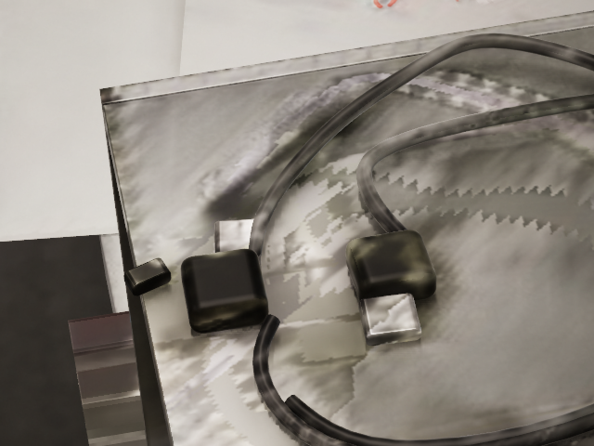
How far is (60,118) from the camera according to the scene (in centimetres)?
82.9

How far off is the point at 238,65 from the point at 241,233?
328 millimetres

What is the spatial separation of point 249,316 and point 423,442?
5.7cm

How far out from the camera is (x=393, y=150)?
1.798ft

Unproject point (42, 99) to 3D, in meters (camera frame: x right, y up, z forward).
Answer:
(-0.102, 0.049, 0.832)

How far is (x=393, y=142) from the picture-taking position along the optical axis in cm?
54.8

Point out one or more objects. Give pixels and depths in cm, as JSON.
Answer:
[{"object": "black cable connector", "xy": [206, 282], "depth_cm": 51.2}]

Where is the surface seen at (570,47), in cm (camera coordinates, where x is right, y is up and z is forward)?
(7.4, 4.8, 56.2)

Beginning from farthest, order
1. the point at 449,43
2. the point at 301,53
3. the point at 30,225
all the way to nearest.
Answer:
the point at 301,53, the point at 30,225, the point at 449,43

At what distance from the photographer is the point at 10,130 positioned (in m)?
0.82

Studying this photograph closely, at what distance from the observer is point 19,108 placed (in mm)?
826

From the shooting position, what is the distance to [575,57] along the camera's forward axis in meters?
0.56

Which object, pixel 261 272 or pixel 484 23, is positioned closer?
pixel 261 272

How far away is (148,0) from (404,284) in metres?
0.40

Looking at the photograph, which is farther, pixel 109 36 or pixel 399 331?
pixel 109 36

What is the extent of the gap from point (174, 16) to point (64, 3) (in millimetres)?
46

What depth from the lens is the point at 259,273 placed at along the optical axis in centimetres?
51.5

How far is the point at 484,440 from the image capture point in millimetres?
485
